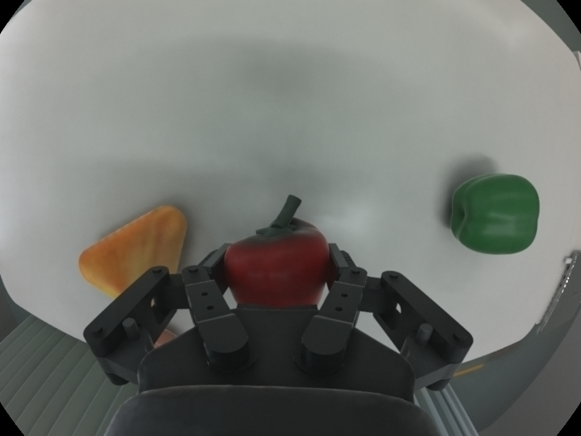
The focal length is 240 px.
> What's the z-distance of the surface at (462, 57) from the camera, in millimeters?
156
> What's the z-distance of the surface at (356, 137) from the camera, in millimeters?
182
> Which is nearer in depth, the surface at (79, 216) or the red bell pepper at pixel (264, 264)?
red bell pepper at pixel (264, 264)
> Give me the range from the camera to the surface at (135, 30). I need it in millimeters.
144
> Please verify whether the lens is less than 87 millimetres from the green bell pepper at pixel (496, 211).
no
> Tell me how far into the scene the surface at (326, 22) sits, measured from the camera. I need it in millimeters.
153
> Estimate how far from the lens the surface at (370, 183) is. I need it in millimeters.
193
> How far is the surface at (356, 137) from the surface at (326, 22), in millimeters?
107
